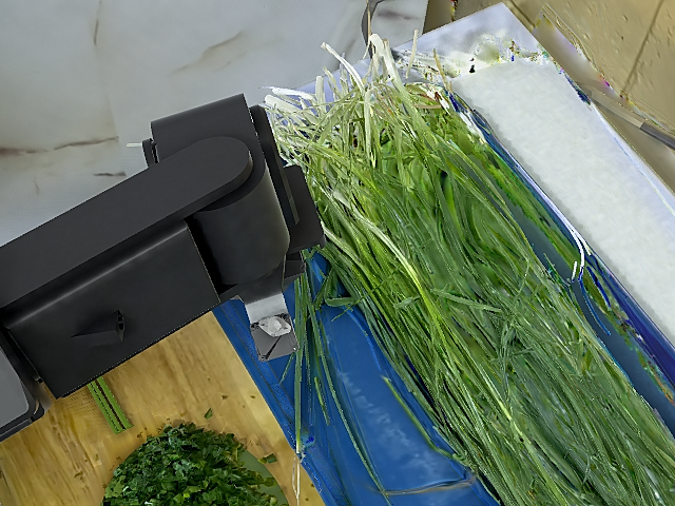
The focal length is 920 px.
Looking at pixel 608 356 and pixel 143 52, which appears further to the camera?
pixel 143 52

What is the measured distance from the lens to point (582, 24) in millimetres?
935

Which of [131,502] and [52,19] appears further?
[131,502]

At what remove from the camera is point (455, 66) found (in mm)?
869

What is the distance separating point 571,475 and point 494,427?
0.062 metres

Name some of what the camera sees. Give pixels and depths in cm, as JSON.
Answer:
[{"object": "grey power cord", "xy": [633, 120], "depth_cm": 85.1}]

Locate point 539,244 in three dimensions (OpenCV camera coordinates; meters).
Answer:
(0.168, -0.007, 0.764)

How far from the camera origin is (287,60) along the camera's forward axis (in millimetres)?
962

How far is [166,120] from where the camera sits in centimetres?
53.9

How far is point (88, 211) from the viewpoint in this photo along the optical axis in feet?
1.577

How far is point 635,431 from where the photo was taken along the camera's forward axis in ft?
2.108

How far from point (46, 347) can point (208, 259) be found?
3.79 inches

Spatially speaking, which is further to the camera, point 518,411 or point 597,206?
point 597,206

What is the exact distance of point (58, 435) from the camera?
908 mm

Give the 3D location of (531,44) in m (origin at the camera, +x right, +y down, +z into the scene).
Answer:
(0.187, -0.201, 0.886)

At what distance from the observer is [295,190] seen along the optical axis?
63.3cm

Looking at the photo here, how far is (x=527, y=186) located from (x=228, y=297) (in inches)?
13.77

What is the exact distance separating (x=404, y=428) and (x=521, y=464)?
0.095m
